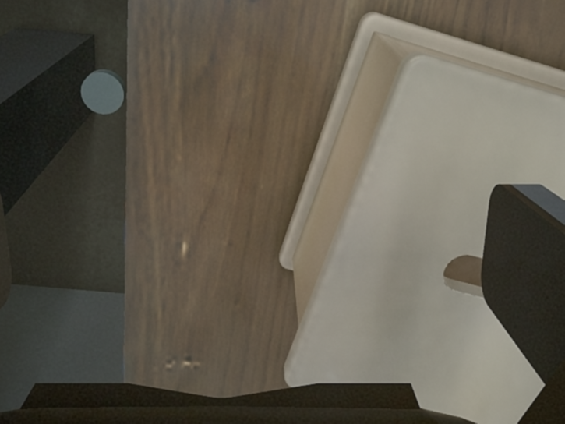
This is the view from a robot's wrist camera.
Advance the TCP 5 centimetres along its approach direction: would it remain short of the spot at (322, 362)? Write 1 for yes and 0 for no.
=> 1
Robot: what's my move to the spot at (445, 237) in my own frame, on all axes, in centimeters? No need to be exact.
=> right: 7 centimetres, then down: 5 centimetres, then forward: 11 centimetres
Would the jaws have to travel up or down in the wrist-cam image to be aimed directly at the spot at (322, 362)?
=> down
how far left-right is the spot at (301, 196) relative to the hand
Answer in centimeters. No need to be exact.
=> right: 2 centimetres
